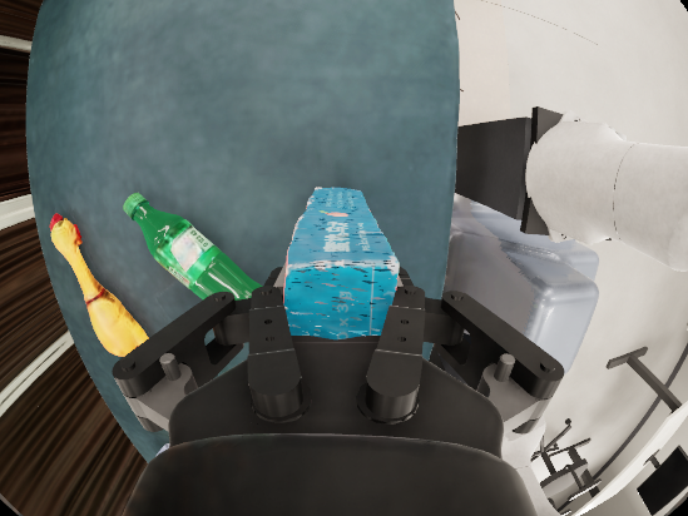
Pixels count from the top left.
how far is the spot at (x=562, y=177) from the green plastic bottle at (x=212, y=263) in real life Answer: 41.2 centimeters
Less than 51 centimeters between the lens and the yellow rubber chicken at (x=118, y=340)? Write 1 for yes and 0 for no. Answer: 1
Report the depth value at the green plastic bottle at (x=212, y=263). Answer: 31.1 centimeters
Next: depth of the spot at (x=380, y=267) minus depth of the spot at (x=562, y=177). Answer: -14.9 centimeters
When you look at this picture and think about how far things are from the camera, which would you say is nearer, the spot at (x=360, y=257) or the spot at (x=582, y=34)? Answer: the spot at (x=360, y=257)
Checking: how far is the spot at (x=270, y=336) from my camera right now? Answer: 7.9 centimeters
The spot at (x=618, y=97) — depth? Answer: 86.2 centimeters
